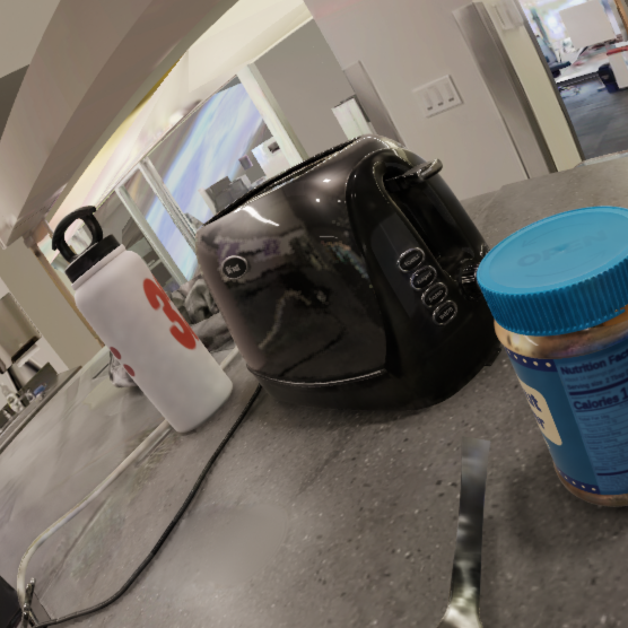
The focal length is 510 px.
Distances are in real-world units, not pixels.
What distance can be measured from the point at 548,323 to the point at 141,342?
1.505 ft

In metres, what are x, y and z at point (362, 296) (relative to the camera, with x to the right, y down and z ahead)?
(0.031, -0.011, 0.336)

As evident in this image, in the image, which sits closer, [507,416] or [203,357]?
[507,416]

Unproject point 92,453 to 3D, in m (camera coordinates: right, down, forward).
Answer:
(-0.365, 0.207, 0.761)

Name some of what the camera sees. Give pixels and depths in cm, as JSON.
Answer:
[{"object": "white cord", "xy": [61, 523], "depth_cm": 53.0}, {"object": "white water bottle", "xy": [165, 345], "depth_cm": 54.8}, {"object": "black toaster", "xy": [393, 329], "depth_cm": 33.8}, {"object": "container", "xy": [575, 254], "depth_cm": 17.4}]

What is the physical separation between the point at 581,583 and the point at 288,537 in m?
0.200

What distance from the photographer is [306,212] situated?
33.2 centimetres

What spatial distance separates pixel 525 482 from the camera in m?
0.248

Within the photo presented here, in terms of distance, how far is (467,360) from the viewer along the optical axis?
0.352 metres

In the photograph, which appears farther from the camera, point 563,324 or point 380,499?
point 380,499

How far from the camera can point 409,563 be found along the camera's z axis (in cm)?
24.7

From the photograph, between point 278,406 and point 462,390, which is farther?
point 278,406

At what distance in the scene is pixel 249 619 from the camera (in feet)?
0.905

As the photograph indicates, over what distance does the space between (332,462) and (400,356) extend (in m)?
0.096

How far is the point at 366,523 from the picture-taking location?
293mm

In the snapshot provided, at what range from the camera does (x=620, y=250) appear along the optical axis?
15.6 centimetres

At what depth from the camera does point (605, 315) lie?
0.155m

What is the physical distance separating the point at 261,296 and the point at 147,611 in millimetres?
259
